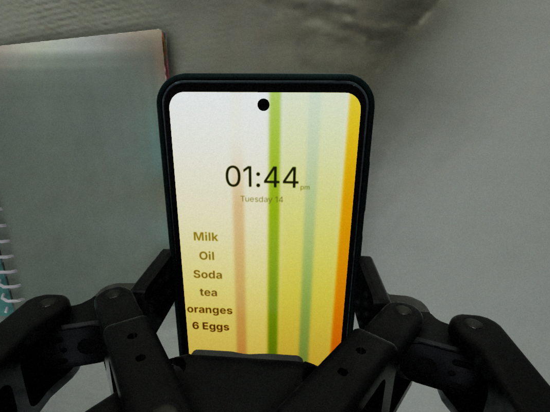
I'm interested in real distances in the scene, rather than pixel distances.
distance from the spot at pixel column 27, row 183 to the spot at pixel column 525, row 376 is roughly 0.259 m
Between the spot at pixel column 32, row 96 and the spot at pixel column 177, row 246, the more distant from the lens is the spot at pixel column 32, row 96.
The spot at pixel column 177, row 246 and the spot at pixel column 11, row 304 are 0.184 m apart.
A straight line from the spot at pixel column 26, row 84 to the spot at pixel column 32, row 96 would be 0.007 m long.
